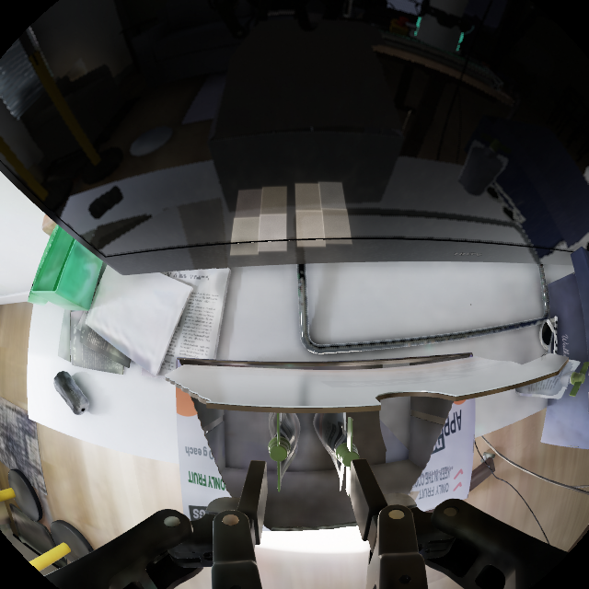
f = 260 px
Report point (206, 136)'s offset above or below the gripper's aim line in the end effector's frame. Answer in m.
For the arm to point straight at point (206, 136), its up/down shift in the end effector's frame is 0.184 m up.

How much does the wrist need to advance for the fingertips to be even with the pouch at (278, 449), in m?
The pouch at (278, 449) is 0.058 m ahead.

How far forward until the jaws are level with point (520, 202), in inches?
2.7 in more.

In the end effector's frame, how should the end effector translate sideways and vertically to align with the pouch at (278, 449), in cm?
Move the gripper 1.8 cm to the left and 1.9 cm down.

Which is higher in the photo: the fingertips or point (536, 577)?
In the photo, the fingertips appear higher than point (536, 577).

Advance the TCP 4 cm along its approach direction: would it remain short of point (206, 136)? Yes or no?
No

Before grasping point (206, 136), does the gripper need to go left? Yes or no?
Yes

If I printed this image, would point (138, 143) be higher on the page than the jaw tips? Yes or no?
Yes.

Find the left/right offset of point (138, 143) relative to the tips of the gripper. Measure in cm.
Approximately 10.5 cm to the left.

